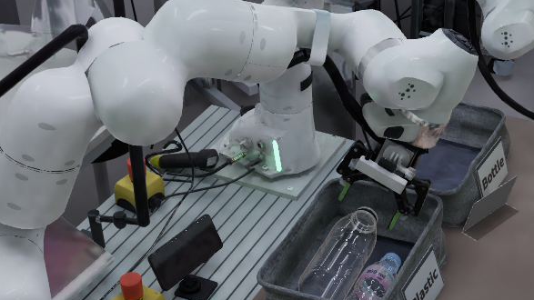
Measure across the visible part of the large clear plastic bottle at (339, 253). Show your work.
Physical size ≈ 7.5 cm
Opposite edges: (323, 243), (362, 266)
Size in the image = sqrt((362 - 323)^2 + (266 - 243)^2) = 45 px
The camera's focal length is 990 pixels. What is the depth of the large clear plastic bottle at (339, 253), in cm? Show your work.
Distance from the camera = focal length * physical size / size in the image = 990 * 7.5 / 45 = 165.0 cm
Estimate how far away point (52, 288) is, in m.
1.742
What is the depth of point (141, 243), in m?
1.951
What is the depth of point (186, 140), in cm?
226.5
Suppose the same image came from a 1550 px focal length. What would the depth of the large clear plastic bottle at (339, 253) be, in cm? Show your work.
Distance from the camera = focal length * physical size / size in the image = 1550 * 7.5 / 45 = 258.3 cm
